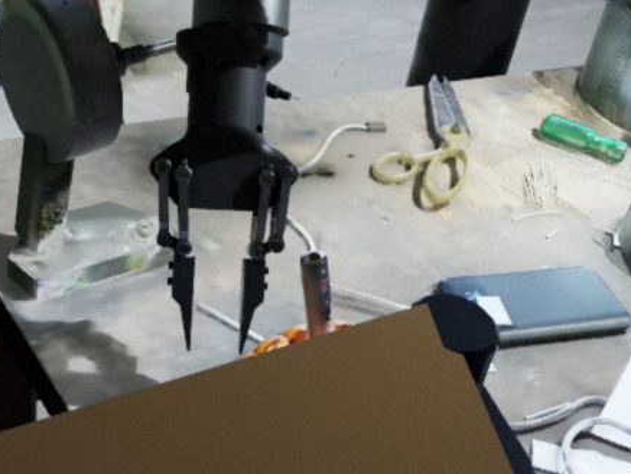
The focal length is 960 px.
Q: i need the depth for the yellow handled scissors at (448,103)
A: That's 1002 mm.
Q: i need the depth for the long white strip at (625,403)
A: That's 695 mm.
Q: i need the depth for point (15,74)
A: That's 657 mm.
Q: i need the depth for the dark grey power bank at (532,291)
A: That's 769 mm.
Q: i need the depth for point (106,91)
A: That's 612 mm.
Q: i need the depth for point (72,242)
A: That's 711 mm.
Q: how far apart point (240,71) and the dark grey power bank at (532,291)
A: Around 316 mm, point to point.
